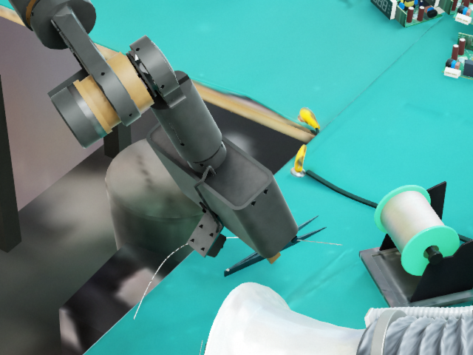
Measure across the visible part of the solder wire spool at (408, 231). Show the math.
Actual size ≈ 4.9 cm
Edge pixels: (393, 242), (435, 213)
Size in pixels = √((435 − 393)² + (242 − 213)²) = 51 px
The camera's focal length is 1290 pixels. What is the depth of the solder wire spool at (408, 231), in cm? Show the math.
Distance from the camera = focal length × actual size ÷ size in pixels = 1290 × 4.9 ÷ 51 = 123.9 cm
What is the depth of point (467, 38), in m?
1.592
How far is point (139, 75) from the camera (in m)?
1.067
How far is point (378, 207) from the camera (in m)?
1.248
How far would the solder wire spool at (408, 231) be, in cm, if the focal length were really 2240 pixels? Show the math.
Distance from the camera = focal length × actual size ÷ size in pixels = 2240 × 4.9 ÷ 51 = 215.2 cm
